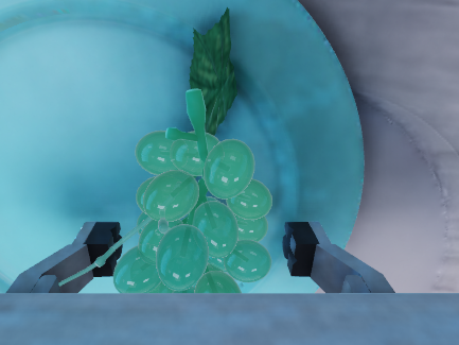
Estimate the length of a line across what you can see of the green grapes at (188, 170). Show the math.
Real span ≈ 5.8 cm
Opposite edges: (136, 143), (268, 212)
Span in the image = sqrt((268 - 136)^2 + (212 - 143)^2) = 149 px
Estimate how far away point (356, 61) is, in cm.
13.2
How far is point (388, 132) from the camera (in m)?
0.15
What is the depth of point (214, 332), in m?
0.08
